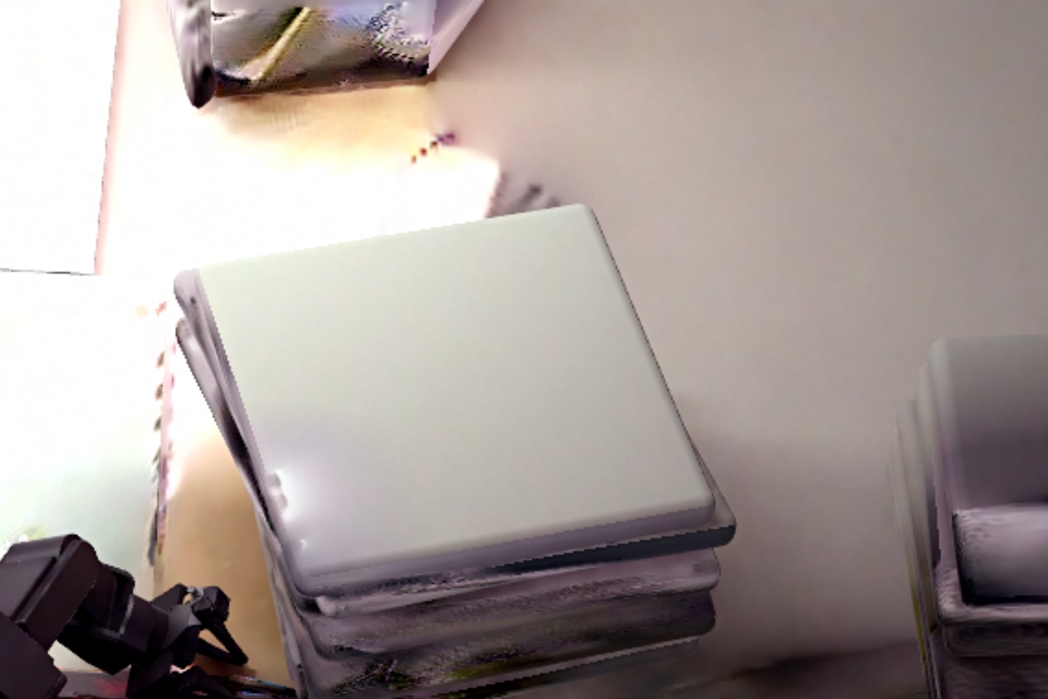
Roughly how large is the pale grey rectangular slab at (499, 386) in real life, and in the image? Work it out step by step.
Real span ~ 36.7 cm
Opposite edges: (242, 434), (656, 357)
Span in the image = sqrt((656 - 242)**2 + (434 - 357)**2) = 421 px
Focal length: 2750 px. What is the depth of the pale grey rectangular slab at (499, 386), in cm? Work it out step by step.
Depth = focal length * real span / span in the image = 2750 * 36.7 / 421 = 239.7 cm
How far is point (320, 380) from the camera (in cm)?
235.6
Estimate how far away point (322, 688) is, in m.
2.358
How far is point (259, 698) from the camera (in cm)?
256.6
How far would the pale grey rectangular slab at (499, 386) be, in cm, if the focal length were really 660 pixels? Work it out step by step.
Depth = focal length * real span / span in the image = 660 * 36.7 / 421 = 57.5 cm
